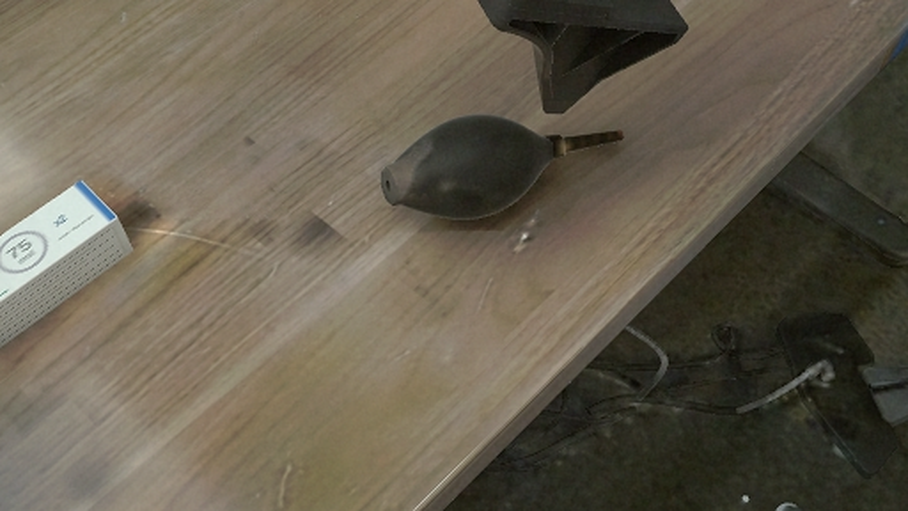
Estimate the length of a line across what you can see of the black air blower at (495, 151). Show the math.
Real span ≈ 4.8 cm
Opposite edges: (473, 113), (521, 195)
Span in pixels = √((521 − 473)² + (195 − 113)²) = 95 px
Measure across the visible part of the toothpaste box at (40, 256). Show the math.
Real span ≈ 4.4 cm
Opposite edges: (16, 223), (69, 296)
Span in pixels = √((69 − 16)² + (296 − 223)²) = 90 px
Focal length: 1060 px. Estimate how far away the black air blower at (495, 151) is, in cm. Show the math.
Distance from the camera = focal length × real span / span in pixels = 1060 × 4.8 / 95 = 53.6 cm
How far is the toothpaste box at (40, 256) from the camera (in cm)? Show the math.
Distance from the camera = focal length × real span / span in pixels = 1060 × 4.4 / 90 = 51.8 cm
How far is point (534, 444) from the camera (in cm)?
142.3
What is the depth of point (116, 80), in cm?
63.1
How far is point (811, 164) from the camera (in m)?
1.650
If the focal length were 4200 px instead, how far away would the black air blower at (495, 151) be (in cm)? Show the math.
Distance from the camera = focal length × real span / span in pixels = 4200 × 4.8 / 95 = 212.2 cm
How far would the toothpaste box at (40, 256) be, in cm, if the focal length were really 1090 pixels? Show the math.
Distance from the camera = focal length × real span / span in pixels = 1090 × 4.4 / 90 = 53.3 cm
